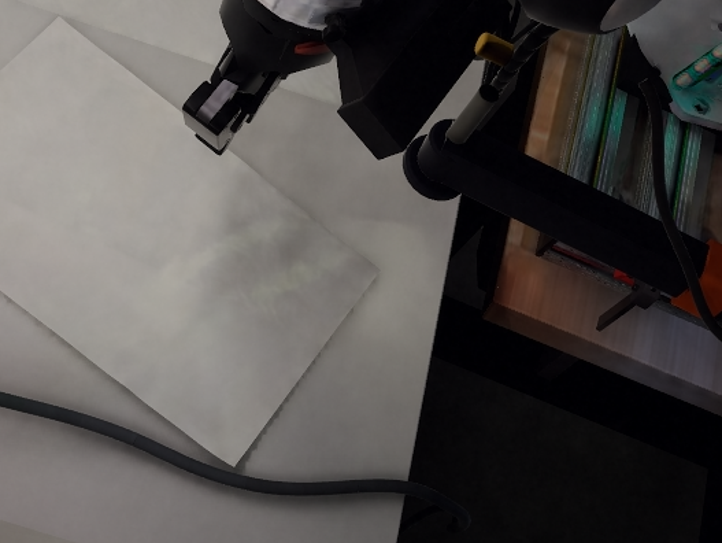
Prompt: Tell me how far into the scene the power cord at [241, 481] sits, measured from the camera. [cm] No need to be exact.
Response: 80 centimetres.

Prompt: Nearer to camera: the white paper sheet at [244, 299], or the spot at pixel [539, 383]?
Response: The white paper sheet at [244, 299].

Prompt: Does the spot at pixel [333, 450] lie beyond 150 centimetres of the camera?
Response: No.

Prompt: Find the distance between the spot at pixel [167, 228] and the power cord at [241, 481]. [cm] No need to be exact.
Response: 18 centimetres.

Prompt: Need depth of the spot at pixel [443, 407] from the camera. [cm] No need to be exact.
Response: 189 centimetres.

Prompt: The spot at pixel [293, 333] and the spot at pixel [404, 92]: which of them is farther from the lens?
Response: The spot at pixel [293, 333].

